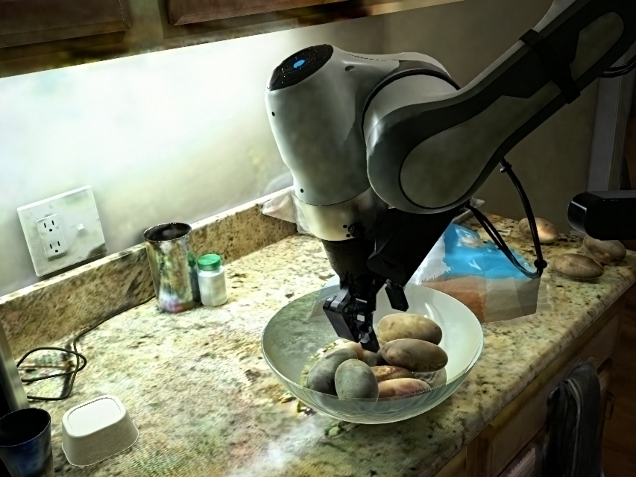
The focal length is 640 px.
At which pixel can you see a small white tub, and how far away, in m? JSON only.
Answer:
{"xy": [98, 438], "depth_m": 0.807}

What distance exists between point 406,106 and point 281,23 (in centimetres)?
42.8

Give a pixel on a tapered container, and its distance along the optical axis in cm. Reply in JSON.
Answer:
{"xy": [28, 455], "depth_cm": 73.5}

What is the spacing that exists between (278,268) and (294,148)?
69.8 cm

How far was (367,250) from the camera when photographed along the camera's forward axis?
2.176 ft

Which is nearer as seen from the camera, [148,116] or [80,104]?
[80,104]

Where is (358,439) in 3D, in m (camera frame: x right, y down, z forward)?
(0.051, 0.256, 0.813)

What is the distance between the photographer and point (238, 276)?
125.0 centimetres

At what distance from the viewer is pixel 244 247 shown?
52.15 inches

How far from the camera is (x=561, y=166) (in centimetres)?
236.6

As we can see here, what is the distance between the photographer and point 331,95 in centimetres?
56.1

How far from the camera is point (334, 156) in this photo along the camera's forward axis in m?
0.587

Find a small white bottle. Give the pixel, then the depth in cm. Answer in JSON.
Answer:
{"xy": [216, 294], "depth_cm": 113.6}

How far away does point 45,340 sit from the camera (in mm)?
1067

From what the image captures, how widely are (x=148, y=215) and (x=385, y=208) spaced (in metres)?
0.637

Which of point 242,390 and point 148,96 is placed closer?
point 242,390

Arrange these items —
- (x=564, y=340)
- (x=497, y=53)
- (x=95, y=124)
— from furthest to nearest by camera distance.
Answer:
(x=497, y=53) > (x=95, y=124) > (x=564, y=340)

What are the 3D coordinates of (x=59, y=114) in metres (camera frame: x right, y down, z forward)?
(-0.403, -0.194, 1.010)

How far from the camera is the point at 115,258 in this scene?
1.121 m

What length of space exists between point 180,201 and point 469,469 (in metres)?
0.689

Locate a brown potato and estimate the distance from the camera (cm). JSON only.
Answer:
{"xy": [585, 270], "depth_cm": 111.8}

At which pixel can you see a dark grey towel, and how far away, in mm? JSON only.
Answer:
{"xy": [579, 388], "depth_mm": 1040}

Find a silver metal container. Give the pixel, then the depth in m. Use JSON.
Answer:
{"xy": [169, 242], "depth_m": 1.079}
